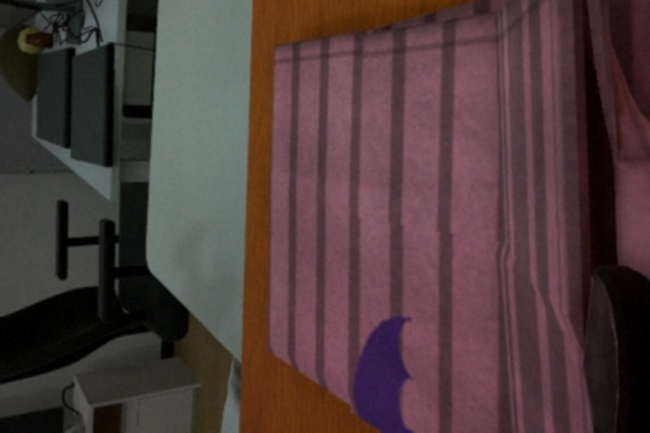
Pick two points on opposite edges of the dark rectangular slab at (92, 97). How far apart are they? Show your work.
Physical span ≈ 26.5 cm
Edges: (91, 164), (93, 49)
Span in the image = √((93 − 91)² + (164 − 49)²) = 115 px
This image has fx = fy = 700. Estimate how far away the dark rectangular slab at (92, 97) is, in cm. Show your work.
Depth = focal length × physical span ÷ span in the image = 700 × 26.5 ÷ 115 = 161.3 cm
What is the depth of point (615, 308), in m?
0.096
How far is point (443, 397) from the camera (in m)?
0.215
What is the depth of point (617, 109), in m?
0.122
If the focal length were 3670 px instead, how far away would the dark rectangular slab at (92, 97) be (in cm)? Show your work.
Depth = focal length × physical span ÷ span in the image = 3670 × 26.5 ÷ 115 = 845.7 cm
